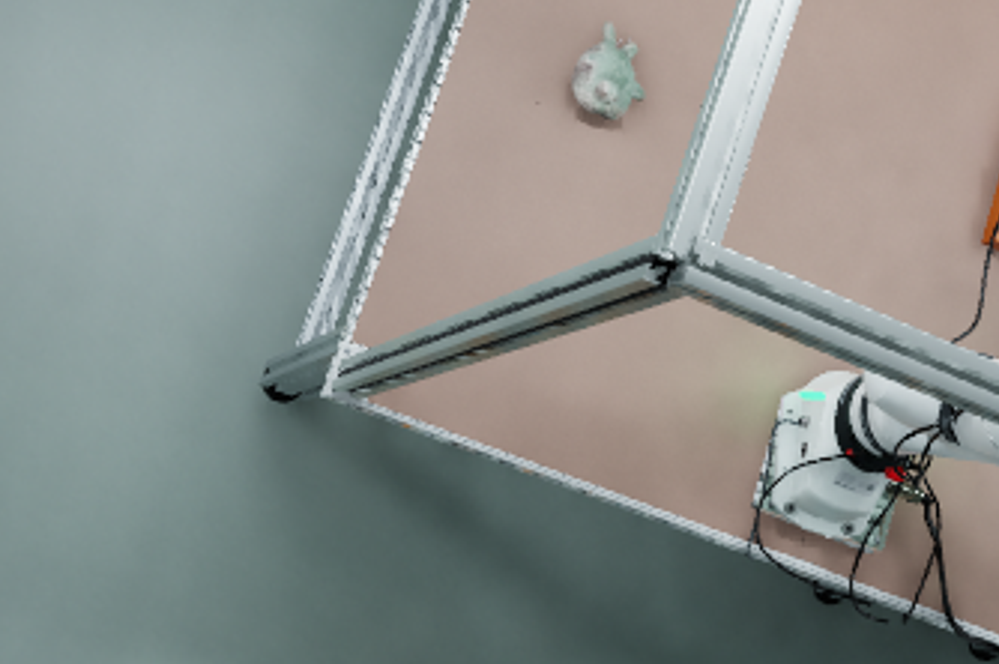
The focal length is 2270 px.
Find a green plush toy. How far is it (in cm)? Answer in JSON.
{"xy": [602, 73], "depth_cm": 294.3}
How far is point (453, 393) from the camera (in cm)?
288.5
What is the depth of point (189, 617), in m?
3.445
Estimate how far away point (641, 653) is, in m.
3.737
